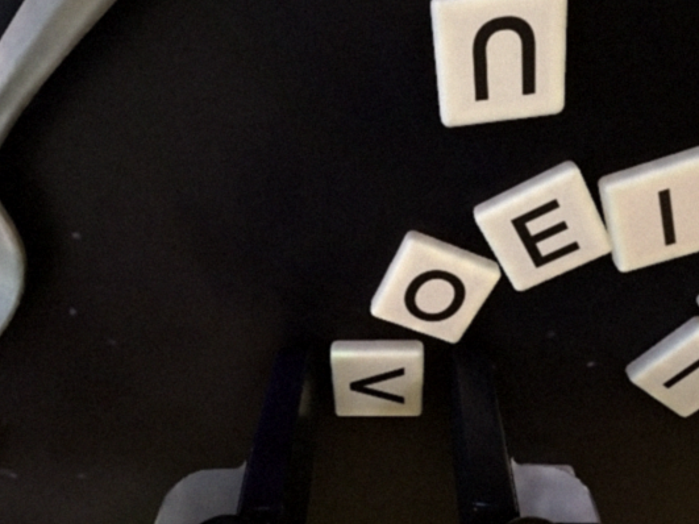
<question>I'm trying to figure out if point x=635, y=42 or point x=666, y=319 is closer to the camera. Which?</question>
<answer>point x=635, y=42</answer>
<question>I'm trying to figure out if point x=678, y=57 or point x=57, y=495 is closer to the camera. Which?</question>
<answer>point x=678, y=57</answer>
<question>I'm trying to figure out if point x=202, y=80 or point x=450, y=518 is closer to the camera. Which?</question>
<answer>point x=202, y=80</answer>
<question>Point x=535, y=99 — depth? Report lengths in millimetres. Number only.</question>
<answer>81</answer>
